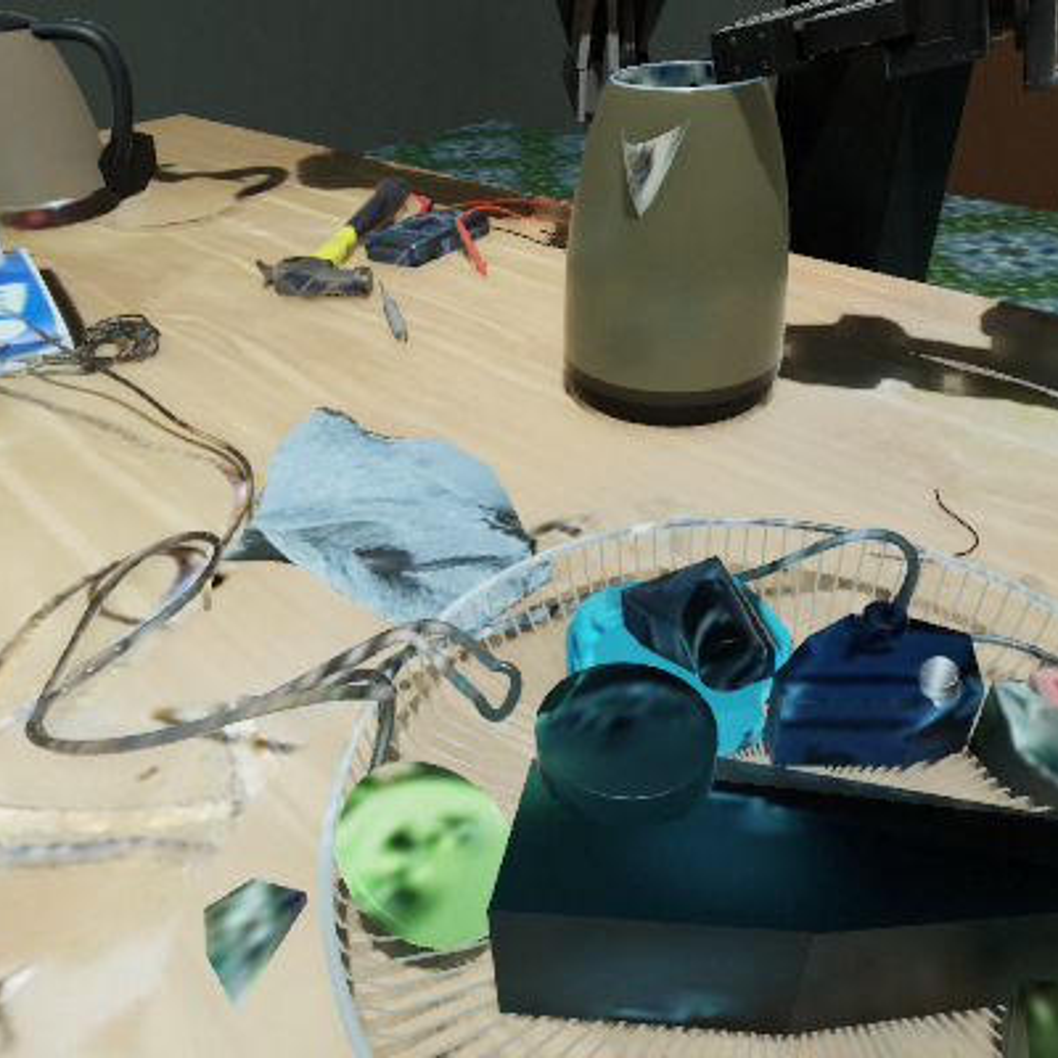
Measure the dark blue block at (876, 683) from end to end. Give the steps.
Real span ≈ 8.0 cm
Opposite edges: (773, 683), (983, 683)
Span in pixels = 983 − 773 = 210 px
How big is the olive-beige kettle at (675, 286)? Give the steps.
Real span ≈ 23.3 cm
Opposite edges: (675, 61), (675, 427)
Span in pixels = 427 − 61 = 366 px
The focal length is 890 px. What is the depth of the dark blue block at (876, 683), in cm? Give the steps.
Depth = focal length × real span ÷ span in pixels = 890 × 8.0 ÷ 210 = 33.9 cm
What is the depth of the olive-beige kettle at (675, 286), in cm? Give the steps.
Depth = focal length × real span ÷ span in pixels = 890 × 23.3 ÷ 366 = 56.7 cm
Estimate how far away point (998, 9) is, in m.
0.426
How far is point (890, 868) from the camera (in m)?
0.261
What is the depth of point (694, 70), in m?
0.564
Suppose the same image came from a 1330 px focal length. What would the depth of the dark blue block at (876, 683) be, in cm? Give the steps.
Depth = focal length × real span ÷ span in pixels = 1330 × 8.0 ÷ 210 = 50.7 cm
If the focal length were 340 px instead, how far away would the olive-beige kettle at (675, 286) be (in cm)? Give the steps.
Depth = focal length × real span ÷ span in pixels = 340 × 23.3 ÷ 366 = 21.6 cm
